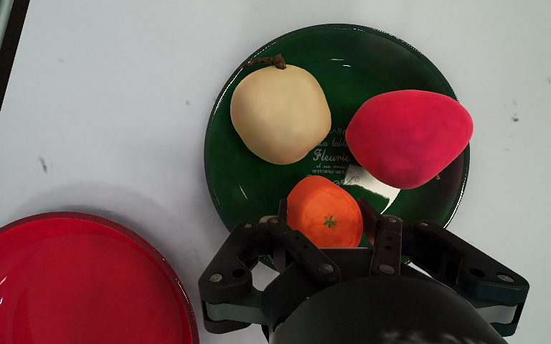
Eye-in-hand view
Q: Between the red round fruit at x=382, y=142 and the pale yellow fruit at x=270, y=112, how far is it? Answer in m. A rough figure will do. Digits only.
A: 0.08
Q: How far from the camera would you say the pale yellow fruit at x=270, y=112 is? Answer in m. A rough figure will do. Digits only.
A: 0.17
Q: does the red round fruit at x=382, y=142 sit further than 0.13 m away from the lens
Yes or no?
A: yes
